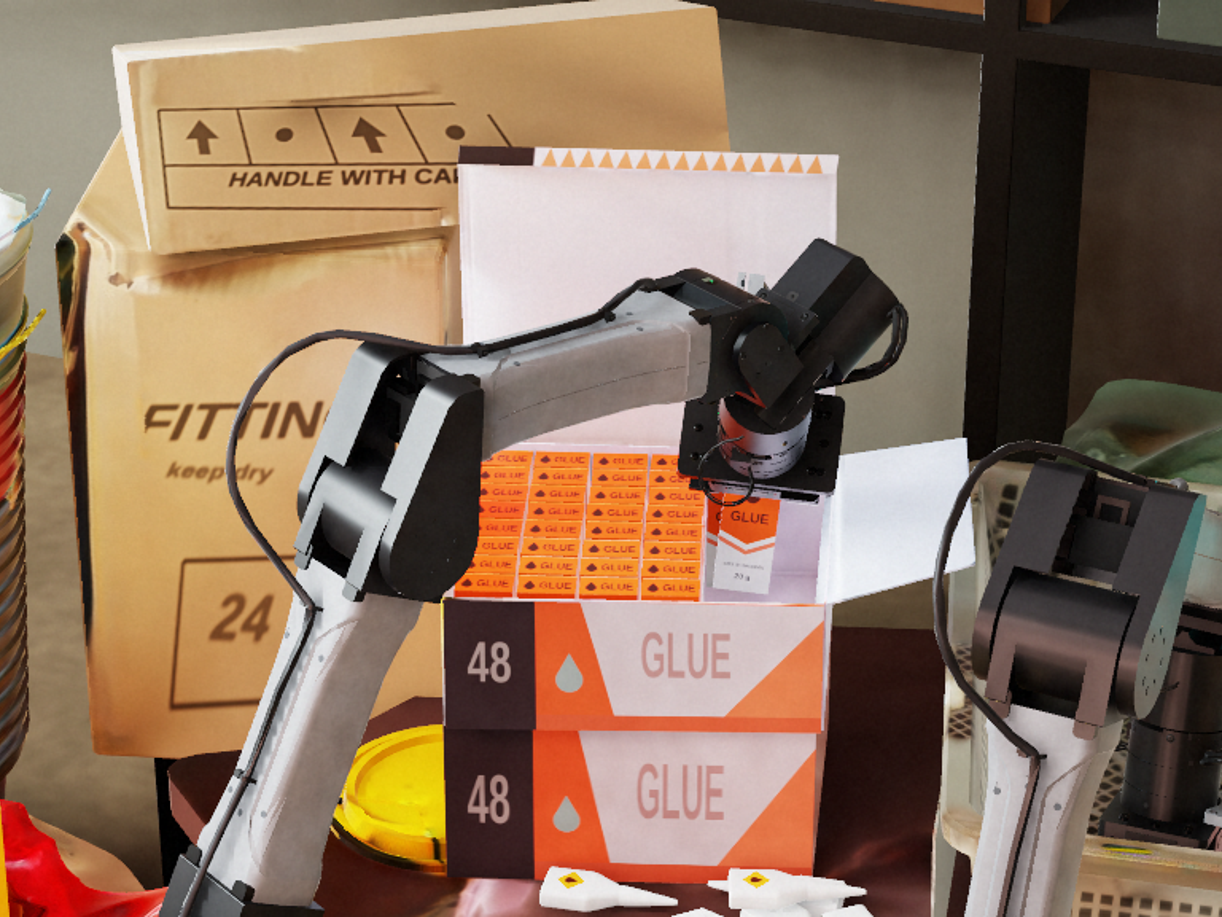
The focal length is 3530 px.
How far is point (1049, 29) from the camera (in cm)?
279.7
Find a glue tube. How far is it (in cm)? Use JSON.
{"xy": [581, 898], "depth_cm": 228.0}
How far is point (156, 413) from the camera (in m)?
2.44
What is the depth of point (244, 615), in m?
2.51
